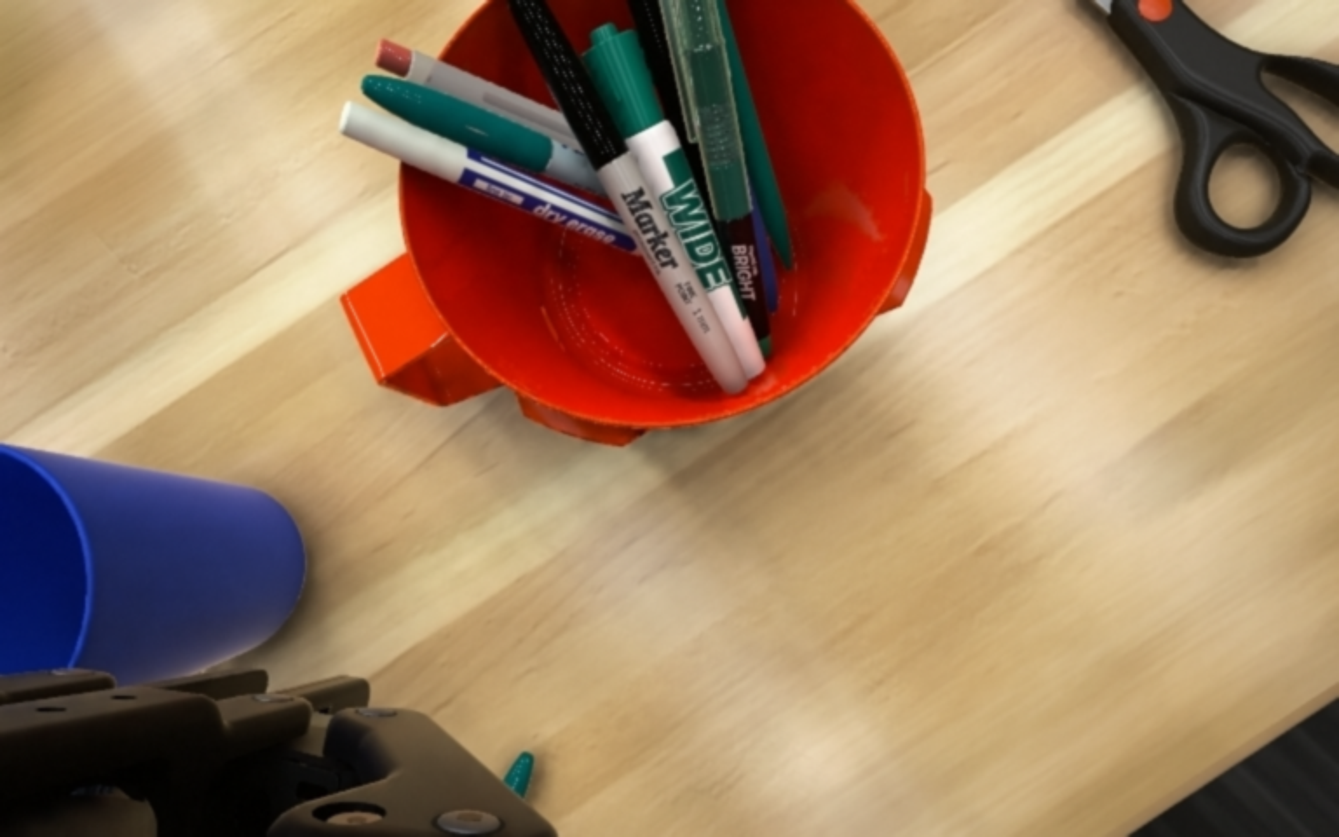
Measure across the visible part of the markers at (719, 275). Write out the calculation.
True span ≈ 8.4 cm
Endpoints: (646, 129), (765, 367)
Apparent span = √((765 − 646)² + (367 − 129)²) = 266 px
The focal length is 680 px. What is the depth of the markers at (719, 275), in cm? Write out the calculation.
Distance from the camera = focal length × true span ÷ apparent span = 680 × 8.4 ÷ 266 = 21.5 cm
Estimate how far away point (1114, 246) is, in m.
0.245
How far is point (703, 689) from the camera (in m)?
0.236
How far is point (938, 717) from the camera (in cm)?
22.9
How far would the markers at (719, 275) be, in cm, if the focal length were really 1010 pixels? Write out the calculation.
Distance from the camera = focal length × true span ÷ apparent span = 1010 × 8.4 ÷ 266 = 31.9 cm
